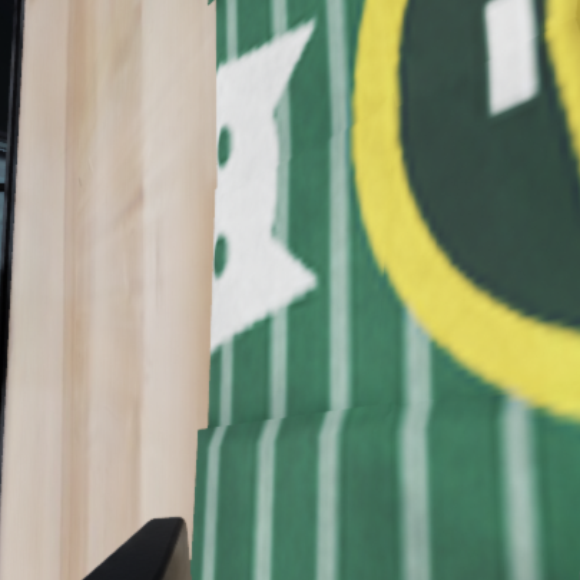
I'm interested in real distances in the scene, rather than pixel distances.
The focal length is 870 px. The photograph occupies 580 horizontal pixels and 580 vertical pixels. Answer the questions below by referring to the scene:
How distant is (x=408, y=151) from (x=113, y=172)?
0.644 ft

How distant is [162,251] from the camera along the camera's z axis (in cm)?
31.8

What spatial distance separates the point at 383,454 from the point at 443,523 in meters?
0.022

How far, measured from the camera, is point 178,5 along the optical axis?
33.8 centimetres

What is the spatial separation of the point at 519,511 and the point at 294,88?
0.439 feet

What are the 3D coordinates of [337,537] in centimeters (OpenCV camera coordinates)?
(1.0, 5.4, 18.9)

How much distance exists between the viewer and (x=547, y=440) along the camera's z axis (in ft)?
0.489

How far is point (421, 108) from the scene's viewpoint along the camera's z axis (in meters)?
0.195

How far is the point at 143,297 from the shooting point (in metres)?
0.325

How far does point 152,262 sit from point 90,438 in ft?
0.250

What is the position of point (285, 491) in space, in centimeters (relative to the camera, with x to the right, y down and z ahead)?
(-0.1, 4.8, 20.8)

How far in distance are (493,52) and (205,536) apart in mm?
145

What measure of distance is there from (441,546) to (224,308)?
10.9 centimetres

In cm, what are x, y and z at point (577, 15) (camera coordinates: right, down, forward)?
(5.5, -5.3, 16.3)

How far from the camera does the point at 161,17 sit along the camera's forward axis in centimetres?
34.9

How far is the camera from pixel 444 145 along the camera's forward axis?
18.6 cm

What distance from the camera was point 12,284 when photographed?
17.56 inches

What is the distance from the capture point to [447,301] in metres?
0.177
